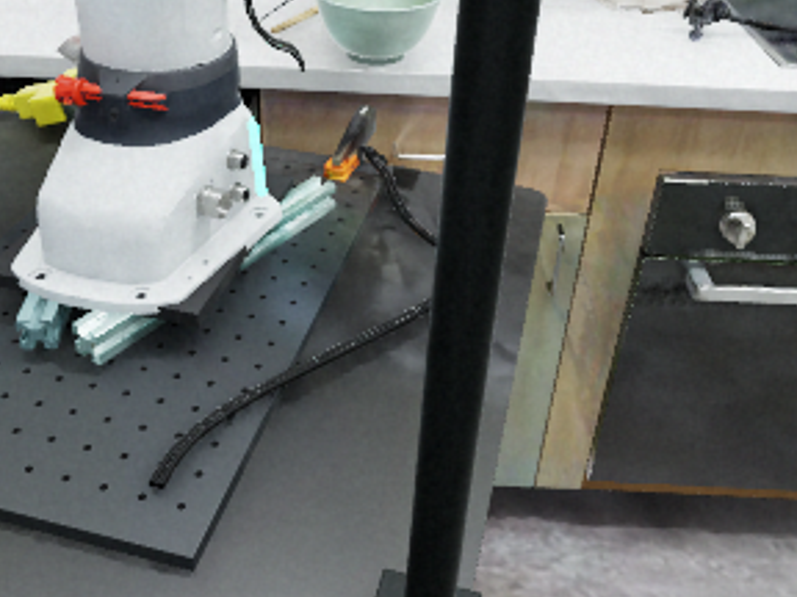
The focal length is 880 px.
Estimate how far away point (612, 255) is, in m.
1.27
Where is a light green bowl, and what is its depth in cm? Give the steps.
Pixel: (399, 4)
Endpoints: (321, 17), (433, 17)
Span in pixels = 433 - 321 = 112 px
Real span: about 13.7 cm
Distance from the camera = focal length * real span / span in pixels = 880 * 13.7 / 112 = 107.6 cm
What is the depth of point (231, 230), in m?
0.69
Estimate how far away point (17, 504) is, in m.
0.52
